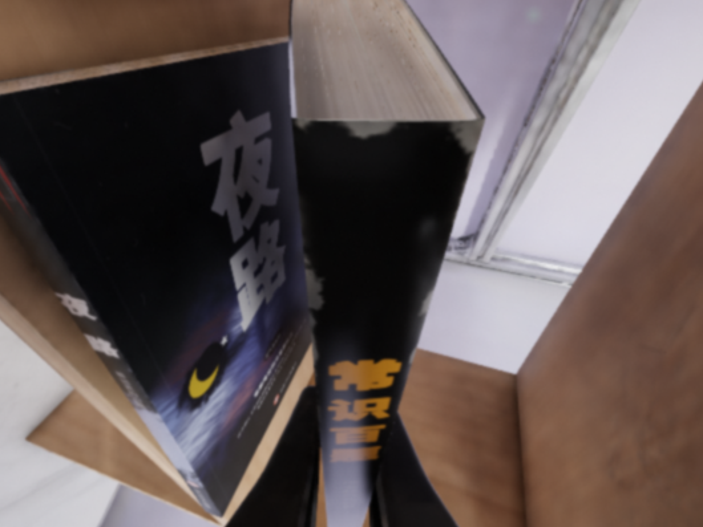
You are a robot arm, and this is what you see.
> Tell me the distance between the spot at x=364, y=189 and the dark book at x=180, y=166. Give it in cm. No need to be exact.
They're about 10cm apart.
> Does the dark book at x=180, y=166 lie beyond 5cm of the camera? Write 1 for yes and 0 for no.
1
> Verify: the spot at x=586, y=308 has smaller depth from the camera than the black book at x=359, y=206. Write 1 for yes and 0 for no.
0
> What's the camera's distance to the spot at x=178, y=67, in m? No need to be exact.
Roughly 0.09m.
